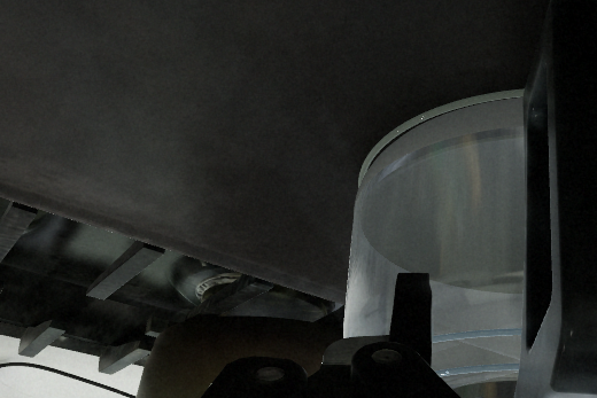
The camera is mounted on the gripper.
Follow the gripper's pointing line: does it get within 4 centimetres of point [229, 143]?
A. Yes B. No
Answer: B.
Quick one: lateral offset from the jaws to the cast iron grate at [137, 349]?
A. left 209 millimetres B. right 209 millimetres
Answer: A.
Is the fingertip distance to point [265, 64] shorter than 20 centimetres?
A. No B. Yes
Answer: B.
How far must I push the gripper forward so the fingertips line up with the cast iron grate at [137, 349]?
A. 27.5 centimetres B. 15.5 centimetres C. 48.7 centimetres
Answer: A.
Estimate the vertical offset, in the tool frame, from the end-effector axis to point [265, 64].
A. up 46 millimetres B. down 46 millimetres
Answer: A.
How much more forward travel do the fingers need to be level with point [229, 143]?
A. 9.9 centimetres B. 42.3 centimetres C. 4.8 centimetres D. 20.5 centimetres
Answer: A.
